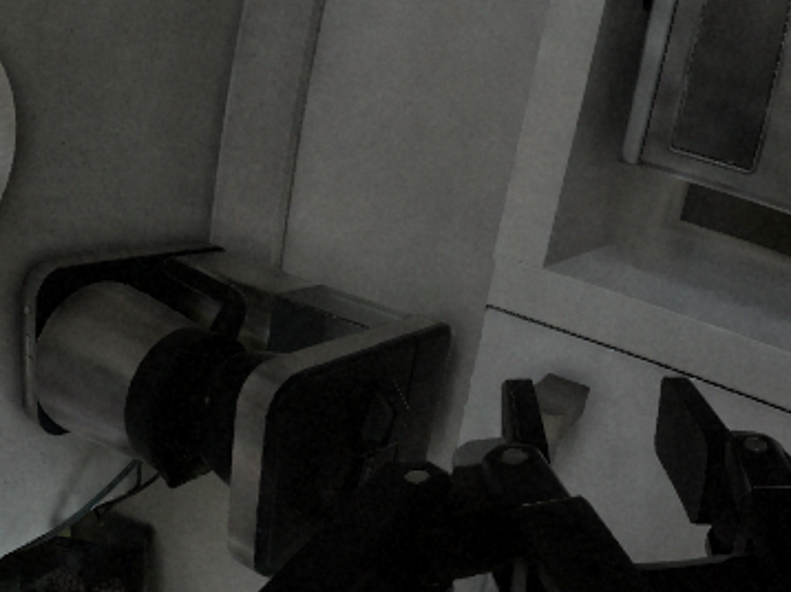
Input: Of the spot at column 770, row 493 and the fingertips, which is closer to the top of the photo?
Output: the fingertips
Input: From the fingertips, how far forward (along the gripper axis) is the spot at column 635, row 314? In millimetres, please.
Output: 55
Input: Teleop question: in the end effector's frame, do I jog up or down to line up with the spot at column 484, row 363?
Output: down
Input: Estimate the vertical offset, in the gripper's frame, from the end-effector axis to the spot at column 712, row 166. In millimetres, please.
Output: up: 59
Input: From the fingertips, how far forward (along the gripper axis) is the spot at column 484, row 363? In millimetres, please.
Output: 78
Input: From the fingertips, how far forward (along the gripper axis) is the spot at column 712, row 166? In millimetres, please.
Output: 61
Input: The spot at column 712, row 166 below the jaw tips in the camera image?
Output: no
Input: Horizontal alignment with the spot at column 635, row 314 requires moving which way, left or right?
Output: right
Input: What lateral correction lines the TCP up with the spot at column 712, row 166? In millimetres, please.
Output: right: 52
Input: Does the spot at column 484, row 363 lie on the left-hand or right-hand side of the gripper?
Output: left
